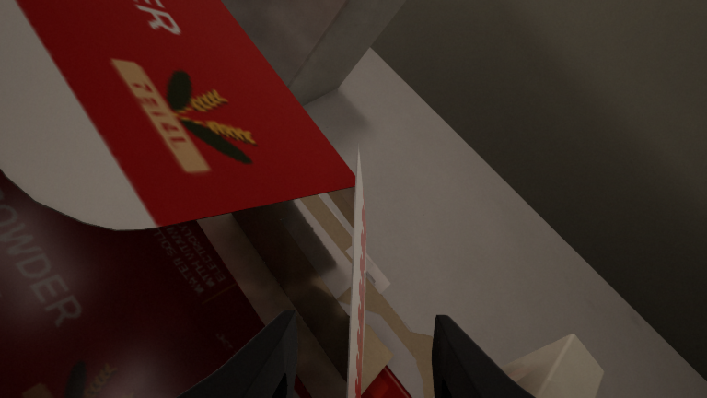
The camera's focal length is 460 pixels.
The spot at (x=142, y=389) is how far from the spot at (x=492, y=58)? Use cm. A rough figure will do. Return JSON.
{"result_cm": 114}
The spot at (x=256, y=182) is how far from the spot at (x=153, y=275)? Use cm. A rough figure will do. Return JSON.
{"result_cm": 15}
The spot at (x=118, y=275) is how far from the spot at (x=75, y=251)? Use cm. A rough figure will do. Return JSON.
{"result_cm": 2}
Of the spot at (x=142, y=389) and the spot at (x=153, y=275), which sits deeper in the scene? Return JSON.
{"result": "spot at (x=153, y=275)"}
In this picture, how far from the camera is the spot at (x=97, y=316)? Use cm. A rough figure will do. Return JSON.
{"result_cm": 22}
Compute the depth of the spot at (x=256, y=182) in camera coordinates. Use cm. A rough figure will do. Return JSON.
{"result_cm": 13}
